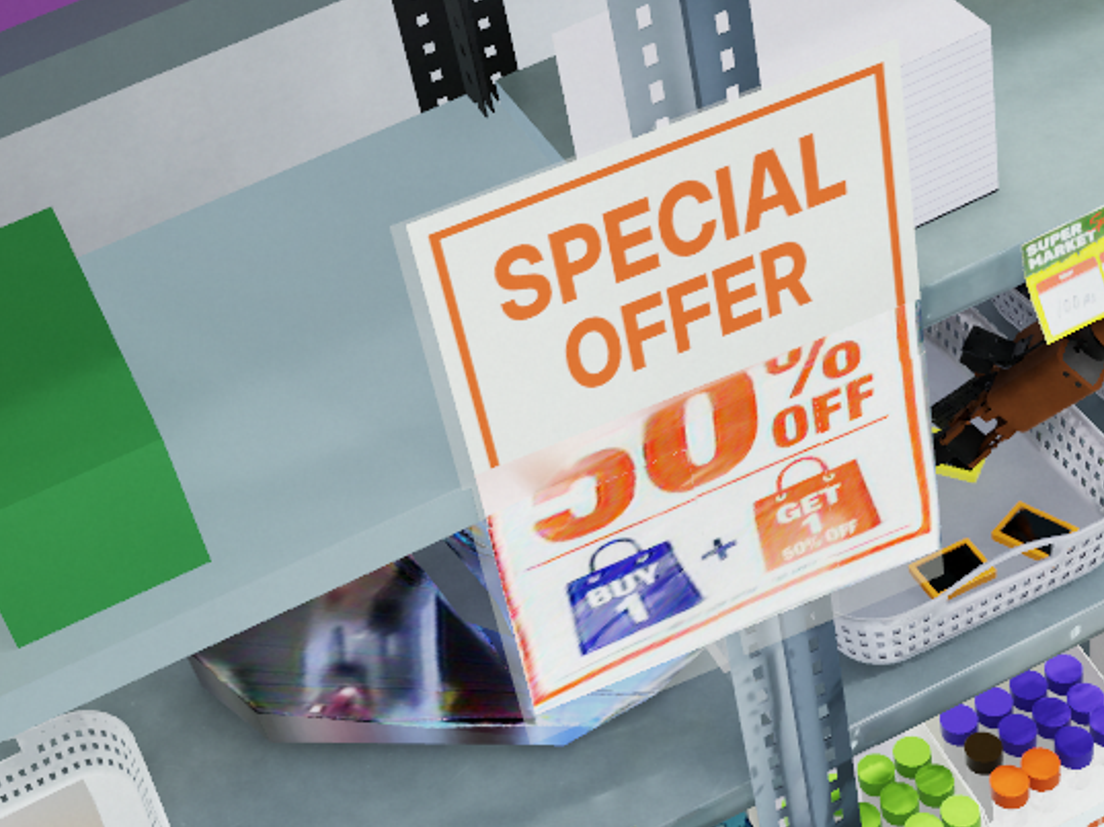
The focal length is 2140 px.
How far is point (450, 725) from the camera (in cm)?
161.6
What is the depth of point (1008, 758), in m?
1.822
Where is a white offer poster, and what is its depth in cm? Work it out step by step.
Position in the image: (653, 487)
Endpoints: (461, 484), (921, 310)
Size in pixels = √((921 - 461)² + (484 - 310)²) = 492 px
Physical size ≈ 30.5 cm
Depth = focal length × physical size / size in pixels = 2140 × 30.5 / 492 = 132.7 cm
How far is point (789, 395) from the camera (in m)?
1.327
